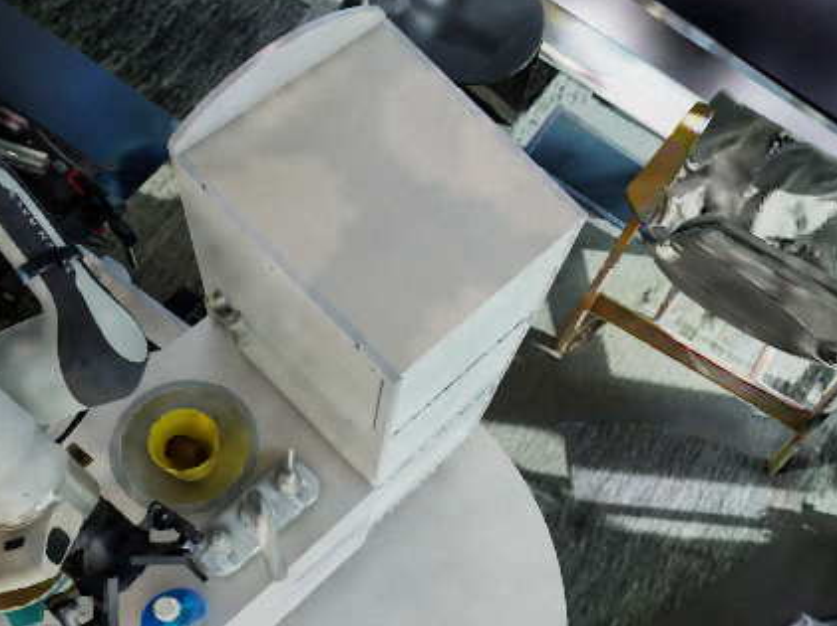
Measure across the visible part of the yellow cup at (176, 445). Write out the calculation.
Real size ≈ 8.7 cm
Opposite edges: (147, 445), (218, 445)
Apparent size = 218 − 147 = 71 px
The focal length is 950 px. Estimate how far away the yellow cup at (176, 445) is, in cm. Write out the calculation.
Distance = focal length × real size ÷ apparent size = 950 × 8.7 ÷ 71 = 116.4 cm
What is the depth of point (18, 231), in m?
0.83
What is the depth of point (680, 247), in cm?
180.8
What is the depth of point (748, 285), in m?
1.83
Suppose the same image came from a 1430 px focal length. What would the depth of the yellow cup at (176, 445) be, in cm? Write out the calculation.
Distance = focal length × real size ÷ apparent size = 1430 × 8.7 ÷ 71 = 175.2 cm
